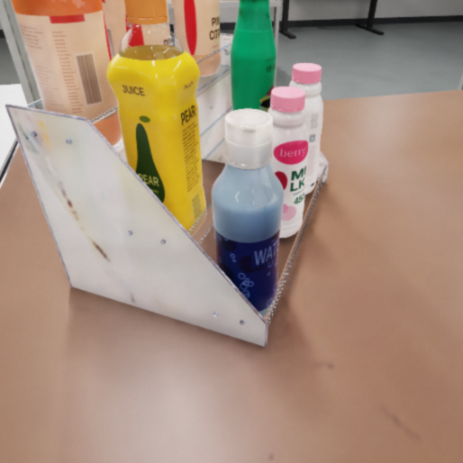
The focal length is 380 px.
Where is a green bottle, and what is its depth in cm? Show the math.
Position in the image: (262, 58)
Edge pixels: (229, 54), (276, 56)
Apparent size = √((276 − 229)² + (56 − 54)²) = 47 px
Real size ≈ 6.4 cm
Distance = focal length × real size / apparent size = 380 × 6.4 / 47 = 51.7 cm
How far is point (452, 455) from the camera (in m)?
0.310
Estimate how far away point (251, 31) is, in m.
0.494
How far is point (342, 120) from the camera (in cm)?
87.7
